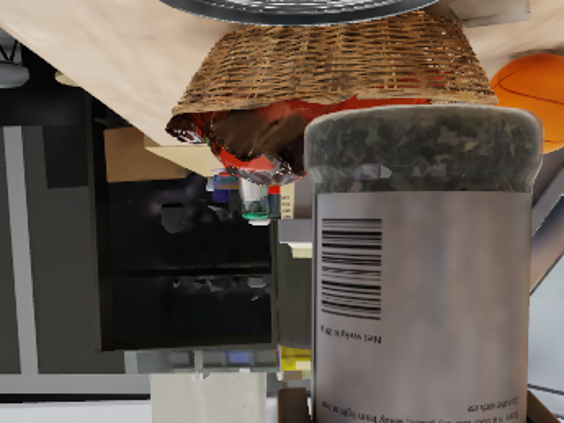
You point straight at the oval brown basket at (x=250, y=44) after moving 1.8 inches left and 4.6 inches up.
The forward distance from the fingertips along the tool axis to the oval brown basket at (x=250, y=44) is 11.9 inches.
